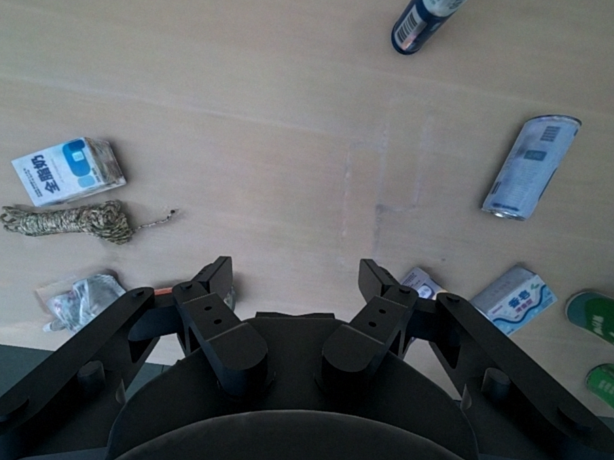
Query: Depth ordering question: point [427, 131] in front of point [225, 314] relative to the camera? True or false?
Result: False.
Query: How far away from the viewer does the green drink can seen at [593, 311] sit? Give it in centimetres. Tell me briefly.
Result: The green drink can seen at [593, 311] sits about 36.7 cm away.
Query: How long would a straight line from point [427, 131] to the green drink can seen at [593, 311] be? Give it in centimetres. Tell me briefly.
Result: Close to 38.4 cm.
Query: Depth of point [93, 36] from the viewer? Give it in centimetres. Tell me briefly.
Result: Around 26.4 cm.
